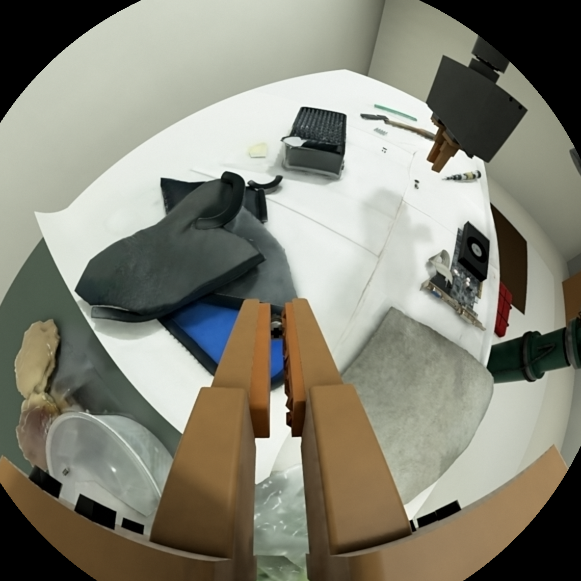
depth from camera for the black rectangular case near [327, 137]
[mm] approx. 312 mm
Give me the difference in range between the black fan heatsink cover near [474, 255] and point [383, 365], the first being farther. [mm] approx. 69 mm
Which sits closer to the camera, point [464, 254] or point [254, 368], in this frame? point [254, 368]
Seen from the camera, which is farther off, the wrinkled lumps near [37, 351] or point [180, 78]? point [180, 78]
How much more remote from the camera is point [494, 375] than point [282, 290], in mm? approx. 226 mm
Estimate depth: the graphics card board near [463, 294]. [mm] approx. 259 mm
